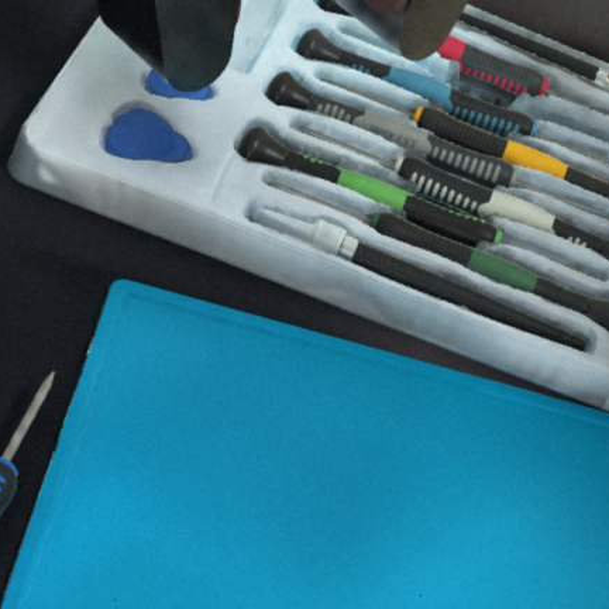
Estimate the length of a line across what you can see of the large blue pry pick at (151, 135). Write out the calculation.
Actual span ≈ 2.8 cm
Edge pixels: (105, 131), (185, 138)
Span in the image = √((185 - 105)² + (138 - 131)²) = 80 px
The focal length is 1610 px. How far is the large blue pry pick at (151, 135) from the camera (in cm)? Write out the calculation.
Distance = focal length · actual span / span in the image = 1610 · 2.8 / 80 = 56.4 cm
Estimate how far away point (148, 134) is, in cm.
56.6
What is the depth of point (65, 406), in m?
0.494
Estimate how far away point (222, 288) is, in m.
0.551
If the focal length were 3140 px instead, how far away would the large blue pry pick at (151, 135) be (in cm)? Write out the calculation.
Distance = focal length · actual span / span in the image = 3140 · 2.8 / 80 = 109.9 cm
